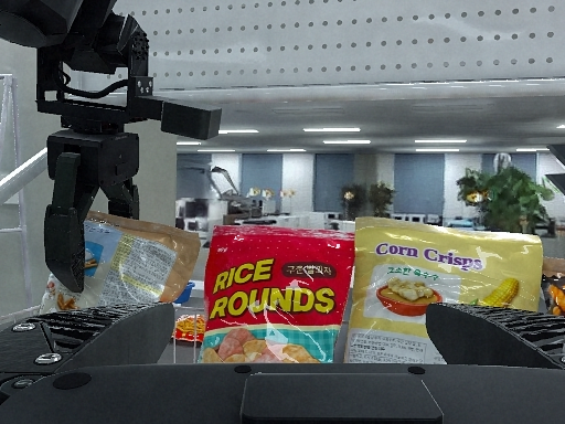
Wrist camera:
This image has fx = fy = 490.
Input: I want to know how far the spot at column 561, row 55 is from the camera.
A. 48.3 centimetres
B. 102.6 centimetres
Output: A
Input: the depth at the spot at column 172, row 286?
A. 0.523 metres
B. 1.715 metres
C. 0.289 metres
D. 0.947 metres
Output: A
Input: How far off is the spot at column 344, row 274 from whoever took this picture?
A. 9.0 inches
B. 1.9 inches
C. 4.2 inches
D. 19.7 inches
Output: D
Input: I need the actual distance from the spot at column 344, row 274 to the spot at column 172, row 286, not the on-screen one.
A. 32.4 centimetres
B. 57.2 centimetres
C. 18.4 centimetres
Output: C
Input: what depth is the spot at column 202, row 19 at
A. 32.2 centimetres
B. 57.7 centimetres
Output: B
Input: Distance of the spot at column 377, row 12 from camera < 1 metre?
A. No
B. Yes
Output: B
